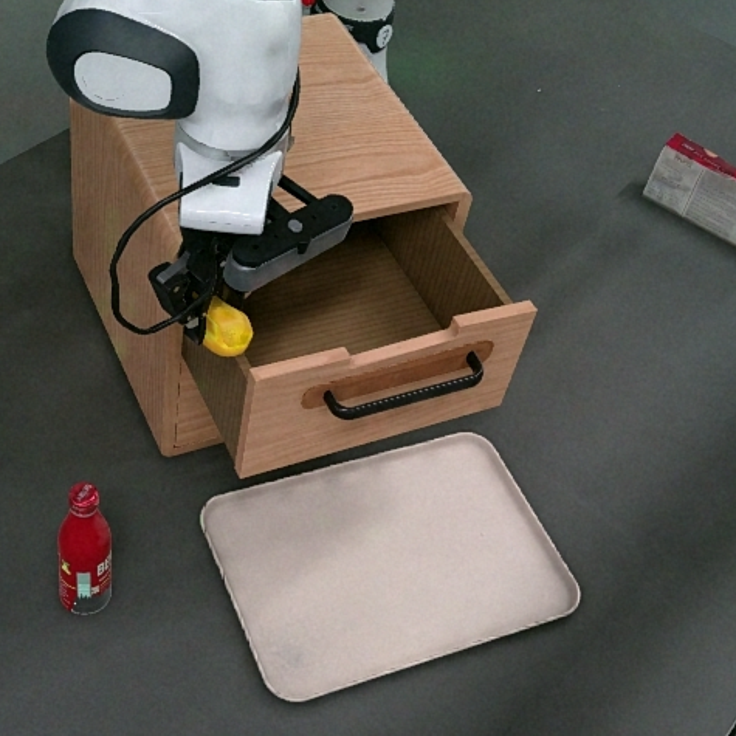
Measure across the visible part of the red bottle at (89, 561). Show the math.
Real size ≈ 5.2 cm
Endpoints: (58, 561), (111, 561)
Size in pixels = 111 - 58 = 53 px
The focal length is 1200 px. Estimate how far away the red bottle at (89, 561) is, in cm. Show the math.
Depth = focal length × real size / size in pixels = 1200 × 5.2 / 53 = 117.7 cm
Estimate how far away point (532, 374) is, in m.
1.578
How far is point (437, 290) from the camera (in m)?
1.347
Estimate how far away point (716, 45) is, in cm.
219.5
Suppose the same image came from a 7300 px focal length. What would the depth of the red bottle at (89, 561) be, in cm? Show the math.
Depth = focal length × real size / size in pixels = 7300 × 5.2 / 53 = 716.2 cm
